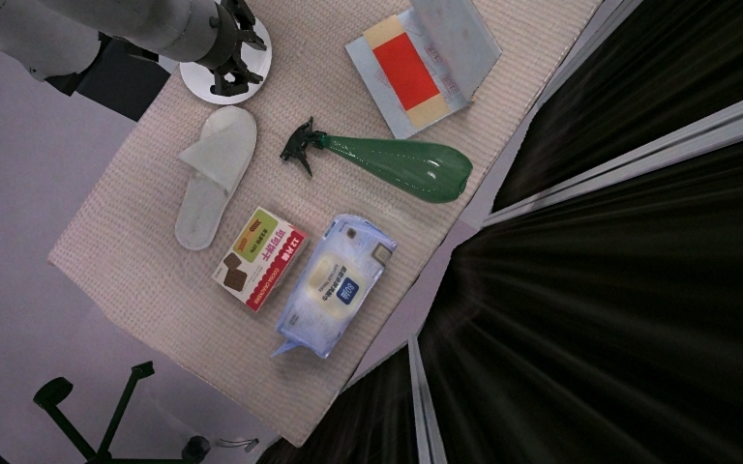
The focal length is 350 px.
Width across the blue tissue pack at x=358, y=244, please. Reply in plain English. -> My estimate is 10.0 centimetres.
Of the white slipper at x=222, y=149 and the blue tissue pack at x=358, y=244, which has the smaller depth? Reply in plain English. -> Closer: the blue tissue pack
